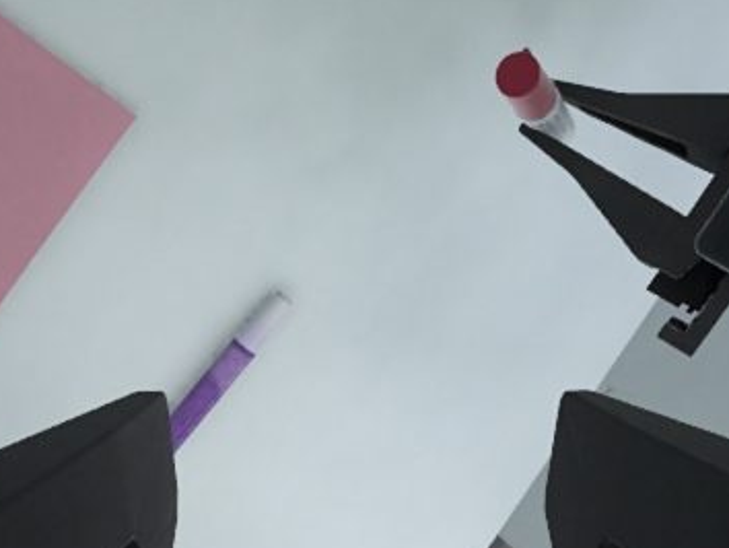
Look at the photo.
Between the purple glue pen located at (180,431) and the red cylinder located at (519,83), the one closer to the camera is the red cylinder.
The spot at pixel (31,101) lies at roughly 288 millimetres from the camera.
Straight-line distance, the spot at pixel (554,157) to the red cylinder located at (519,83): 66 millimetres.
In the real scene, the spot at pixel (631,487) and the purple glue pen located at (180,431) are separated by 378 millimetres, point to point.
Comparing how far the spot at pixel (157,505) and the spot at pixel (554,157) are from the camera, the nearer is the spot at pixel (157,505).
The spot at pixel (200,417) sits 411 millimetres from the camera.
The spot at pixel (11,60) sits 277 millimetres from the camera.
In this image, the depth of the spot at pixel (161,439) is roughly 70 millimetres.
